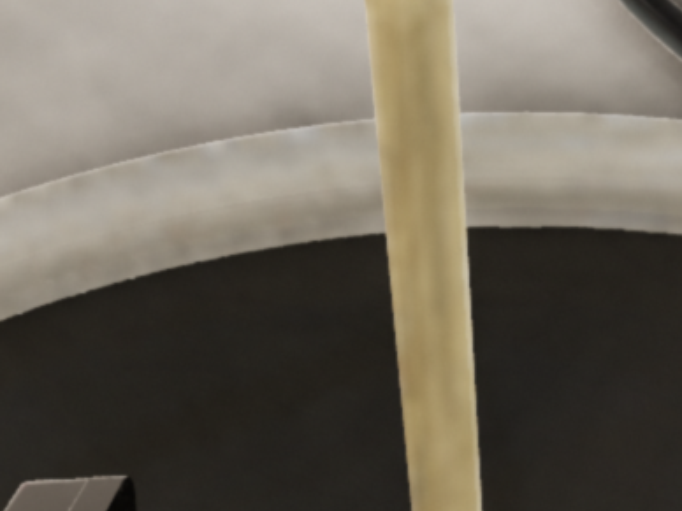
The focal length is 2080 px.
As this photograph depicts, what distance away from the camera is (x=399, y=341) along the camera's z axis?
12.8cm

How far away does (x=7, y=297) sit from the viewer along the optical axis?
30.8 cm

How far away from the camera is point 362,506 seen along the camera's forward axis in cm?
29.9

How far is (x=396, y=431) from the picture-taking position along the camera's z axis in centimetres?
30.1

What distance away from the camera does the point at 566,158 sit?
296mm

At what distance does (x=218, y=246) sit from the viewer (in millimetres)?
308

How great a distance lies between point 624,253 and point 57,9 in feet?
0.341

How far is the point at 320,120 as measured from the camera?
33.5cm

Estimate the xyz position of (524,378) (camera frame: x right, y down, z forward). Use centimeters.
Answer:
(2.7, 1.8, 30.1)

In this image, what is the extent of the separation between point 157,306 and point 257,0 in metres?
0.060

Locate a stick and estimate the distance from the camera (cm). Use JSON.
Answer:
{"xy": [450, 475], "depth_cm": 13.5}

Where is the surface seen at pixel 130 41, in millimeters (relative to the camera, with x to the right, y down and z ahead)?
(-33, -34, 342)

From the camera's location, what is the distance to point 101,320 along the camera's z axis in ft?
1.013
